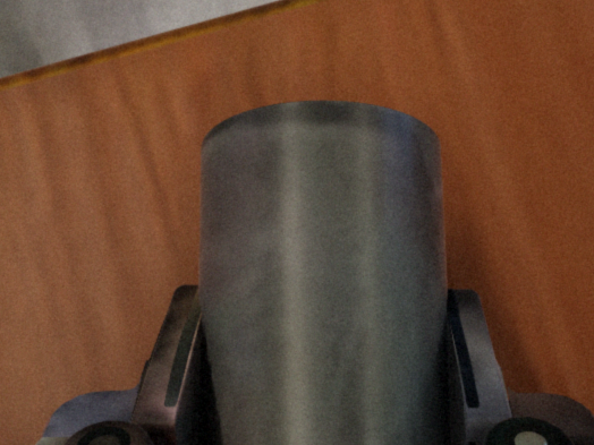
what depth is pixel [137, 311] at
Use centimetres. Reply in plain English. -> 18.1 centimeters, roughly.
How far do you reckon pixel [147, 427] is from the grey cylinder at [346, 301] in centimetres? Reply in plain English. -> I'd say 3.3 centimeters.
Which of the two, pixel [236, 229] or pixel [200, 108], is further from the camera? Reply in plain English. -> Pixel [200, 108] is further.
